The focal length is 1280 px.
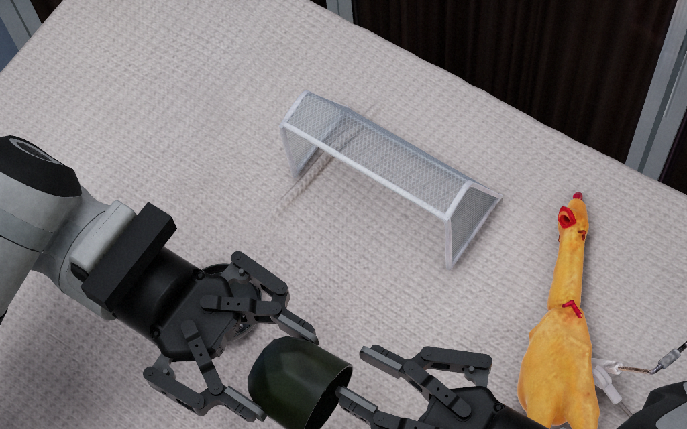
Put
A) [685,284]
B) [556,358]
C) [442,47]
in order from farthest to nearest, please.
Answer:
1. [442,47]
2. [685,284]
3. [556,358]

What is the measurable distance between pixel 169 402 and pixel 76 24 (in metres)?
0.471

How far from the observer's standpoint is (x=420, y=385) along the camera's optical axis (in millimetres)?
1052

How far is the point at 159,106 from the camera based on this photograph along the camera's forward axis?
4.673ft

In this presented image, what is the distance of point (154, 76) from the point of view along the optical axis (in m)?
1.441

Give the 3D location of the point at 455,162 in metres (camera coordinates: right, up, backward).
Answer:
(0.121, 0.056, -1.374)

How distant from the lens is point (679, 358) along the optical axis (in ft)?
4.168

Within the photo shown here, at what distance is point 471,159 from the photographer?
1.375 meters

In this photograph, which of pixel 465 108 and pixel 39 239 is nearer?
pixel 39 239

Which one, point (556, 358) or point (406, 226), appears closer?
point (556, 358)

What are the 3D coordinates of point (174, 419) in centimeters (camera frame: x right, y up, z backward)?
(-16.9, -20.4, -127.4)

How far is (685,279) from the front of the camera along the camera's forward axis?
1.304 meters

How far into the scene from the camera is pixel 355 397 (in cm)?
105.0

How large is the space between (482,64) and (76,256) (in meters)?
0.991

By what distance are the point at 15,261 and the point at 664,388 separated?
1.691ft

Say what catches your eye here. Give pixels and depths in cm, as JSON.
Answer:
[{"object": "orange rubber chicken", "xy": [547, 399], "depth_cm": 119.2}, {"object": "white toy goal", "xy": [460, 206], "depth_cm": 124.7}, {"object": "silver wire stand", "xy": [616, 366], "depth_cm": 120.4}]

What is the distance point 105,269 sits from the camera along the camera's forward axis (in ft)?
3.403

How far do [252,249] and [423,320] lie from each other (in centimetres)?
19.6
